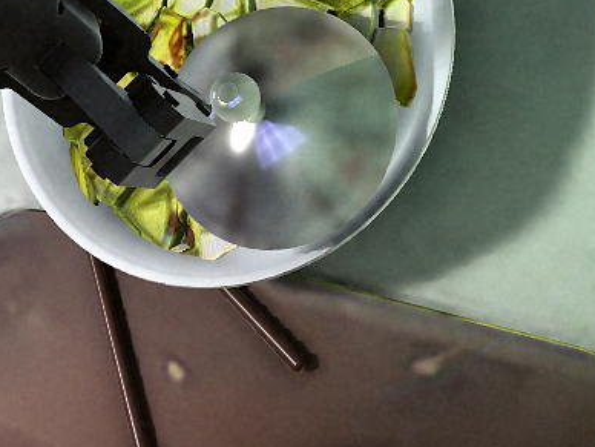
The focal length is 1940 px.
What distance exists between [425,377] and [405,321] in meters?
0.022

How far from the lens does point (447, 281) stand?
72.5cm

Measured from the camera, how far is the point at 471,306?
2.365 feet

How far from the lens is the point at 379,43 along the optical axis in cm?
69.6

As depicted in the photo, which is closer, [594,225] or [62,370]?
[594,225]

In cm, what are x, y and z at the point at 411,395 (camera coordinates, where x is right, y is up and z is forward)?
(4.2, -6.3, 71.7)

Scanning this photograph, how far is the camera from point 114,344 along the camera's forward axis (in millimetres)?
749

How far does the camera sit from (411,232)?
733mm

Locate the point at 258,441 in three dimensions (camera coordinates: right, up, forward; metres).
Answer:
(-0.015, -0.082, 0.732)

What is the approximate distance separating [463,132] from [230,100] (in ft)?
0.441

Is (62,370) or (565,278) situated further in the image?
(62,370)

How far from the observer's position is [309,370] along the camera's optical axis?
73.1 centimetres

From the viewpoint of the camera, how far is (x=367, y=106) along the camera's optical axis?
66.1cm

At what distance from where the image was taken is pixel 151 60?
52.6cm

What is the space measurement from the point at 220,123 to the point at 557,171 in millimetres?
137

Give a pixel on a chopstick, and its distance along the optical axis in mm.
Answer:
[296, 357], 725 mm

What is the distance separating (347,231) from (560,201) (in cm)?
9.1
